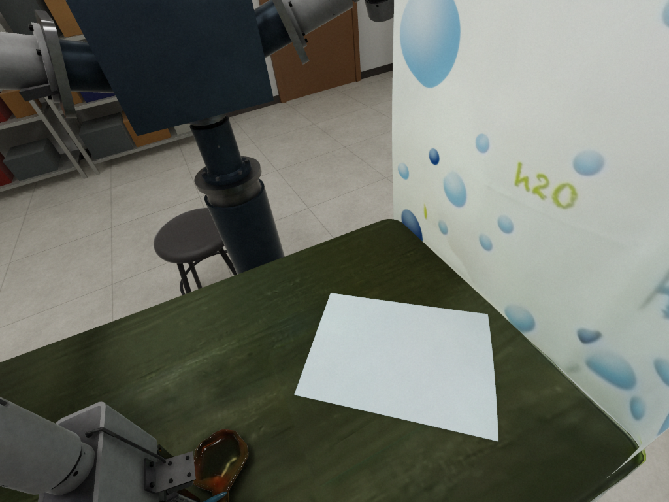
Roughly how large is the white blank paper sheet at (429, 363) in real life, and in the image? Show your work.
True size ≈ 29.7 cm
Endpoints: (314, 337), (494, 378)
Size in pixels = √((494 − 314)² + (378 − 337)²) = 185 px
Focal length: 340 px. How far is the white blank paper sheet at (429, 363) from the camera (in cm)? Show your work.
Distance from the camera = focal length × true size ÷ size in pixels = 340 × 29.7 ÷ 185 = 54.6 cm
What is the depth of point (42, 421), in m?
0.227
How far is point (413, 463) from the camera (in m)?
0.447
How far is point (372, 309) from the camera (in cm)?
63.4
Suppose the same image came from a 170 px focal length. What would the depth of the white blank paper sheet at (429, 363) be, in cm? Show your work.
Distance from the camera = focal length × true size ÷ size in pixels = 170 × 29.7 ÷ 185 = 27.3 cm
